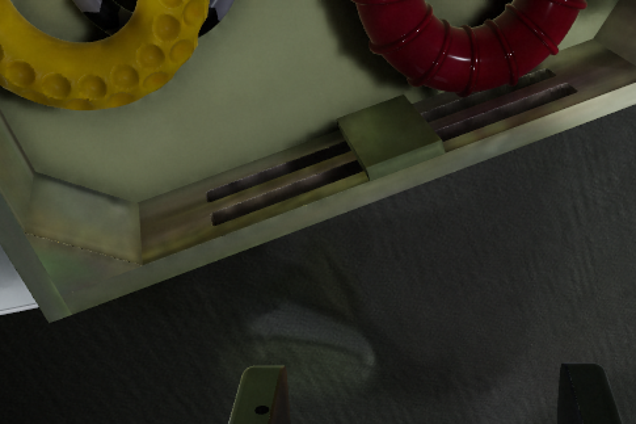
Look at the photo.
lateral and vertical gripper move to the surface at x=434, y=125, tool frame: 0.007 metres to the right / 0.018 metres down.
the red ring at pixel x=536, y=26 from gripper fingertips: 0.217 metres.
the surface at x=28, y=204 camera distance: 0.304 metres.
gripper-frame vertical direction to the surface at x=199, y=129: Down.
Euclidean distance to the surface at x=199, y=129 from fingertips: 0.220 metres.
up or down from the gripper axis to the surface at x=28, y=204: Down.
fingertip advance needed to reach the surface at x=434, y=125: 0.202 metres.
